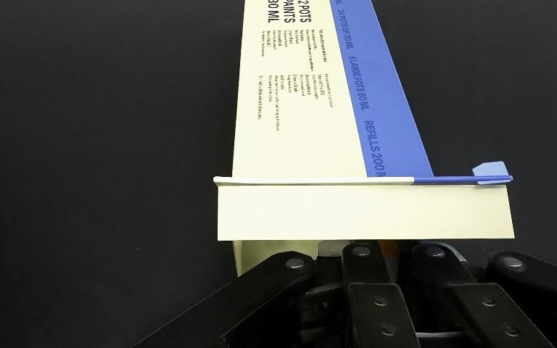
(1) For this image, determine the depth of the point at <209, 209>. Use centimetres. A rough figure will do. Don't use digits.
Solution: Twenty-one centimetres.
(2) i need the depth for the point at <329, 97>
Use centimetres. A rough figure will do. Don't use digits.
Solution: Twenty centimetres.
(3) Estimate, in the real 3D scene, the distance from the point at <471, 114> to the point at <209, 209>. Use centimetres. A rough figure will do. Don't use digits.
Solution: Fifteen centimetres.
